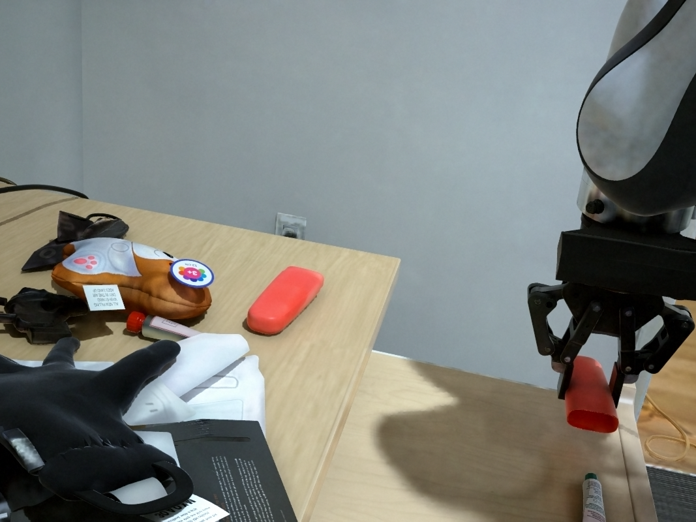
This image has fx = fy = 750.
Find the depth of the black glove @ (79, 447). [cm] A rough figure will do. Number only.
40
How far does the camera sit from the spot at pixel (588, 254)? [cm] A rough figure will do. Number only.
52
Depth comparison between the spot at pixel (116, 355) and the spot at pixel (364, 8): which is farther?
spot at pixel (364, 8)
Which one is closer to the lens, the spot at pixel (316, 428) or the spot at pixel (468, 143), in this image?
spot at pixel (316, 428)
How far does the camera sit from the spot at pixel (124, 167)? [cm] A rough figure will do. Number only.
171
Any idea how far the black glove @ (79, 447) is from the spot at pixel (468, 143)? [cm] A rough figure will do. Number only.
125
